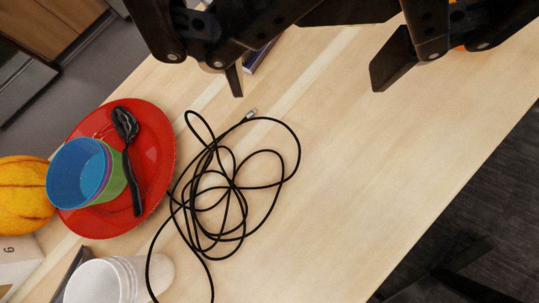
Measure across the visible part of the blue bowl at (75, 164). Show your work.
True size ≈ 12.0 cm
Edge pixels: (59, 208), (93, 139)
Apparent size = sqrt((93 - 59)^2 + (208 - 139)^2) = 77 px
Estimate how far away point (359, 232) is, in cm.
31.1
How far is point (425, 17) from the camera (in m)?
0.075
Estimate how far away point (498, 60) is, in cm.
33.0
